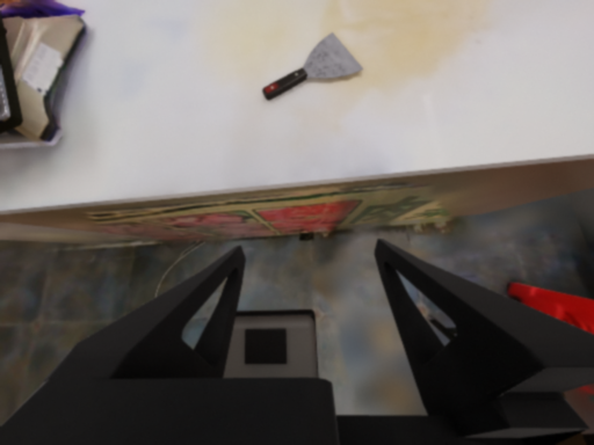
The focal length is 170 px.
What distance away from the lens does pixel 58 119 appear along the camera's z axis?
40.1 cm

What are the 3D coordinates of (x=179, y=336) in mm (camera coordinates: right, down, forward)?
(-42, 40, 61)

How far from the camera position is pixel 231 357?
0.83 meters

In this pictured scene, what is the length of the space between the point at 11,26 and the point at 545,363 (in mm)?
846

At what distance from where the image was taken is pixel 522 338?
0.04m

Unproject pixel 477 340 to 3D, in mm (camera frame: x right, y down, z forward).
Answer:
(53, 34, 51)

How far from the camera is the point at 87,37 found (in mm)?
449

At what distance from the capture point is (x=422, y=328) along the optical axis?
0.283ft

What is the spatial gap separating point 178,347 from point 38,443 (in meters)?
0.03

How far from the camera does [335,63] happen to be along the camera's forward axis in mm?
380

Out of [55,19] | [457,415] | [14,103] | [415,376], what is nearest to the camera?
[457,415]

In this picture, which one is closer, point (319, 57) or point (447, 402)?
point (447, 402)

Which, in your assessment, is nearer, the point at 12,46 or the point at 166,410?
the point at 166,410

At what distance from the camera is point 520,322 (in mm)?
45

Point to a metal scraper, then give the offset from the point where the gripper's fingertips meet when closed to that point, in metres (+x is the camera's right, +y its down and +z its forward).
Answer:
(334,61), offset (0.075, -0.370, 0.263)

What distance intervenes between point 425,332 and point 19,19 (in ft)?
2.79

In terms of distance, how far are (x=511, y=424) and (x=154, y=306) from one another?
0.355 ft

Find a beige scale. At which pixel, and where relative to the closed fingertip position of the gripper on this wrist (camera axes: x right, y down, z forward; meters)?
[59,39], offset (-0.562, -0.445, 0.288)

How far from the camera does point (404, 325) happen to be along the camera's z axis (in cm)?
8.8
